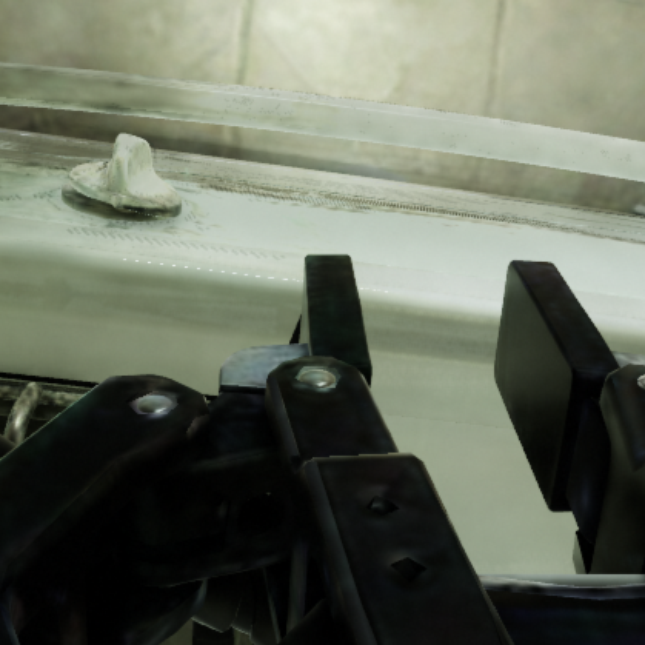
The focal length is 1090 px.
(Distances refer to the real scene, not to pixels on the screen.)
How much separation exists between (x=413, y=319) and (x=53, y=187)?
0.566 feet

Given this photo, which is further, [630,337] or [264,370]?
[630,337]

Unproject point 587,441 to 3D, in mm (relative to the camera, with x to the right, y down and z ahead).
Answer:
(33, 15, 136)

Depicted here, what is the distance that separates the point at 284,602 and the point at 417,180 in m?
1.230

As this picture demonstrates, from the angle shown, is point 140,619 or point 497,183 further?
point 497,183

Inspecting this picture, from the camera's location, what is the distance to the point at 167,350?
1.355 ft

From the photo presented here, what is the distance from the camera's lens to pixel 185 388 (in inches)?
4.77

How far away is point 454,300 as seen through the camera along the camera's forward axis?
41.3cm

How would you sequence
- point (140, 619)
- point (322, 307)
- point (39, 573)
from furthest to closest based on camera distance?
point (322, 307)
point (140, 619)
point (39, 573)

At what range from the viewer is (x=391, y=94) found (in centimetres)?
130.9

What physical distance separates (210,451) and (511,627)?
4.0cm

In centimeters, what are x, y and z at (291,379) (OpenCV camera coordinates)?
(-0.4, 0.6, 12.4)

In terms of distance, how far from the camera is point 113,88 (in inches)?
20.25

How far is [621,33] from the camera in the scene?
1332mm

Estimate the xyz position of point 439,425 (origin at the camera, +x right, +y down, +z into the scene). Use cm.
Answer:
(4.6, 4.0, 43.3)

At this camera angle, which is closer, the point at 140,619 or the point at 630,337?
the point at 140,619

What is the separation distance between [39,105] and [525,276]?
0.406 metres

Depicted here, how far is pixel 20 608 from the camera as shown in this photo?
9.5cm

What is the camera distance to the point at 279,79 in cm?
128.9

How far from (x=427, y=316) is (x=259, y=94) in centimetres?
17.2

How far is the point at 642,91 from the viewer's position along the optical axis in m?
1.348

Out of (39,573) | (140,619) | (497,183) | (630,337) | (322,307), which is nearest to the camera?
(39,573)

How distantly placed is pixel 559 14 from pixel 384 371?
1013mm
